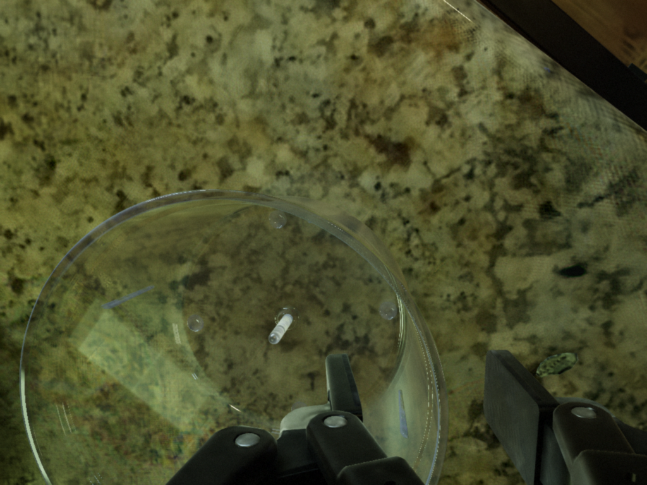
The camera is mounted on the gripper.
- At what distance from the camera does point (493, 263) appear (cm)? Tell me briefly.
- From where the picture was taken, point (493, 263) is about 25.7cm away.
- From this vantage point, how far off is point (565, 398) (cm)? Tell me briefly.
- In this image, the depth of point (565, 398) is roughly 13.7cm.
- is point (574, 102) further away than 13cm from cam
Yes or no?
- Yes.
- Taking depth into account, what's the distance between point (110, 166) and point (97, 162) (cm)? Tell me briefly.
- The Euclidean distance from point (110, 166) to point (97, 162) measures 0.7cm.
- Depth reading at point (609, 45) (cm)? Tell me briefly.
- From the viewpoint of this photo, point (609, 45) is 106.2cm away.
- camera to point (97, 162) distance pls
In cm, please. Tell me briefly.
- The camera sees point (97, 162) at a depth of 27.7cm.
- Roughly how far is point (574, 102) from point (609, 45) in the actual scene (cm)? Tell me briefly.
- A straight line from point (574, 102) to point (609, 45) would be 98.0cm long.
